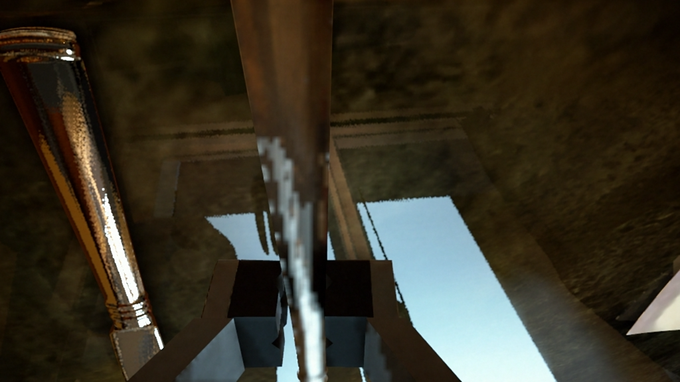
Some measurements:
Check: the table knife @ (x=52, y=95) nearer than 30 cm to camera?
yes
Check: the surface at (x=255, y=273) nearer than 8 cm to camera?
no
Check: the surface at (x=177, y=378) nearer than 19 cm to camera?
yes
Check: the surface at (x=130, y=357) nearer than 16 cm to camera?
no
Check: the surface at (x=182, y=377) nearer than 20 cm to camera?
yes
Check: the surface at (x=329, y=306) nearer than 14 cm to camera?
yes
